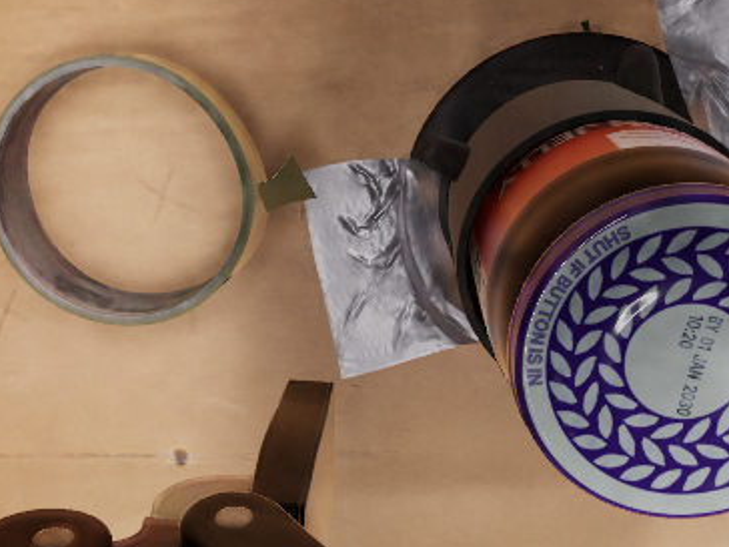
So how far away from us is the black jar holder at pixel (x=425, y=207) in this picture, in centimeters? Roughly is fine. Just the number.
32

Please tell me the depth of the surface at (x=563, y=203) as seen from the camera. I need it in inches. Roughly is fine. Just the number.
8

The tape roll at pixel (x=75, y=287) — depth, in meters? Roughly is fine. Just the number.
0.33

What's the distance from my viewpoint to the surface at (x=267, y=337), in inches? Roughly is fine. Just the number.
14

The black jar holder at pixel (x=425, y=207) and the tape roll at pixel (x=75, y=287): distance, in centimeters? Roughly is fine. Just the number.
11

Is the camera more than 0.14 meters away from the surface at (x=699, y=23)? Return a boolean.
True

